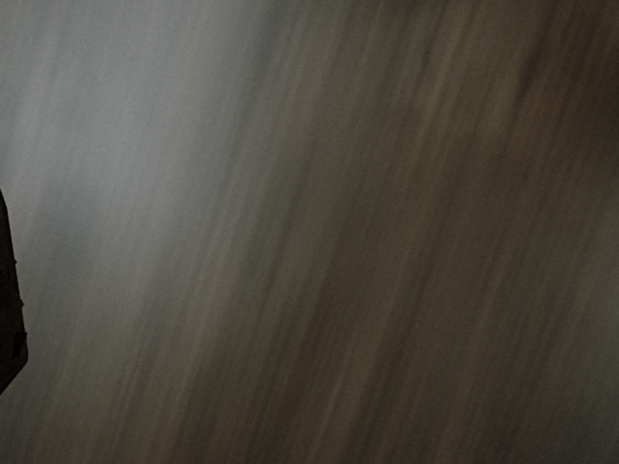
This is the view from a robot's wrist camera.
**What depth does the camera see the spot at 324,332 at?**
around 0.304 m

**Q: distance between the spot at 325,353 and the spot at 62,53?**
around 0.194 m

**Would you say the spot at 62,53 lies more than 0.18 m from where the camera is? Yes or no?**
yes

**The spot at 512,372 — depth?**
around 0.298 m

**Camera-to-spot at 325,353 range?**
around 0.305 m

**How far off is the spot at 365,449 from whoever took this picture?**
around 0.306 m

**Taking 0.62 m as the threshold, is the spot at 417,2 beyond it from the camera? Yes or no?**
no

